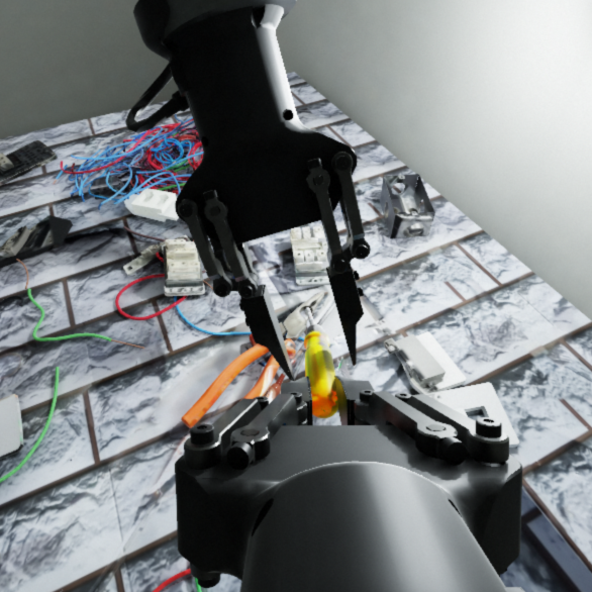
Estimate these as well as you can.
Operator: How far into the scene is the yellow screwdriver near <325, 408>, counting from the camera in millimeters?
Robot: ~208 mm
Operator: Along the viewing direction, how far away is the dark metal wall box near <407, 226> in millimeters?
Robot: ~596 mm
Operator: Given 1000 mm, is the orange handled pliers near <210, 394> nearer the camera than that? Write 1 for yes and 0 for no.
Robot: 1
Operator: I want to know how far the cream socket near <179, 254> is from the camera. I need it in millimeters.
Robot: ~541 mm
Operator: How far is the spot at pixel <27, 53> from where the picture was taken in millimeters?
Robot: ~1396 mm
Operator: How far does the spot at pixel <446, 75> lie from the point of view of this shot in millimeters?
Robot: ~590 mm
Operator: please estimate depth for the spot at pixel <581, 226>
I need it in millimeters.
Robot: ~492 mm
